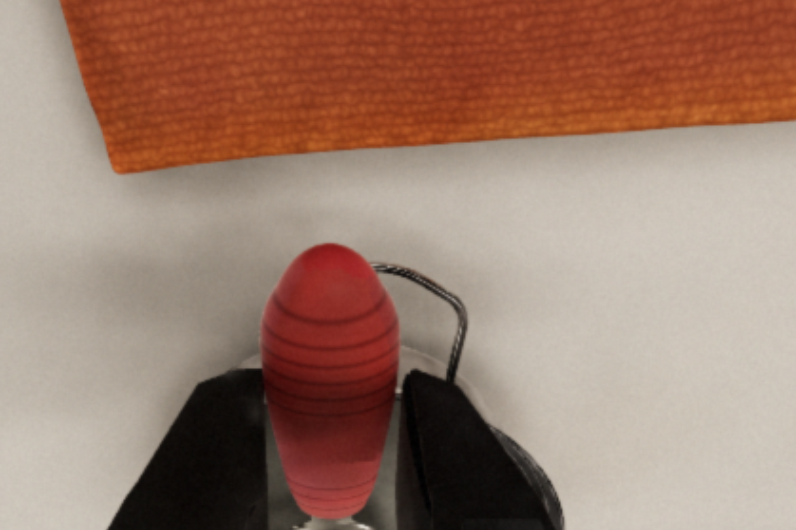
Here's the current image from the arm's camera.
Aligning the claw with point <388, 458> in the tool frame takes 0.017 m to the right and 0.045 m down.
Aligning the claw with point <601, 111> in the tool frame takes 0.048 m to the right and 0.047 m up.
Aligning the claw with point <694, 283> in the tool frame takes 0.082 m to the right and 0.007 m up.
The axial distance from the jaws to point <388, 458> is 0.037 m.
